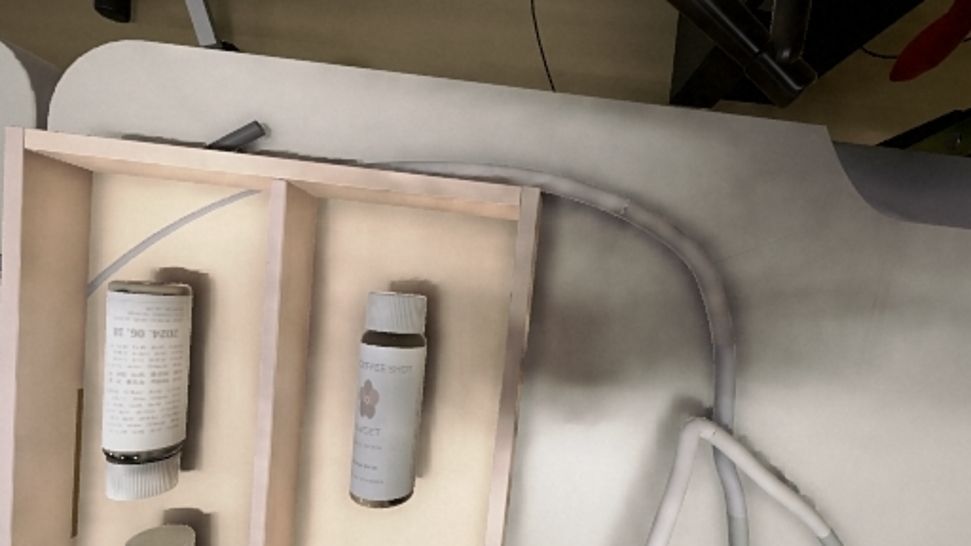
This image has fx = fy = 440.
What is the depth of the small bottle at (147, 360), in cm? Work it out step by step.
True size: about 7.8 cm
Edge pixels: (142, 498), (150, 280)
Apparent size = sqrt((150 - 142)^2 + (498 - 280)^2) = 218 px
Distance from the camera = focal length * true size / apparent size = 440 * 7.8 / 218 = 15.7 cm
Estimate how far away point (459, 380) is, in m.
0.18
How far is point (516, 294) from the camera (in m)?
0.15
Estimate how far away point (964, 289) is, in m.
0.19
